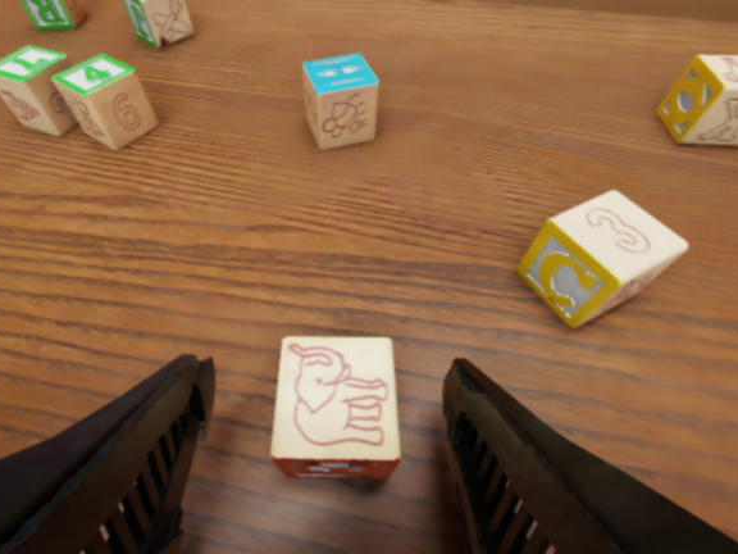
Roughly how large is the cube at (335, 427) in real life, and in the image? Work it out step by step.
True size ≈ 3.7 cm
Endpoints: (335, 478), (337, 337)
Apparent size = √((337 − 335)² + (478 − 337)²) = 141 px
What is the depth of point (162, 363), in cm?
13.1
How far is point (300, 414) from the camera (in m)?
0.090
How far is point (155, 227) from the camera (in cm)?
16.7
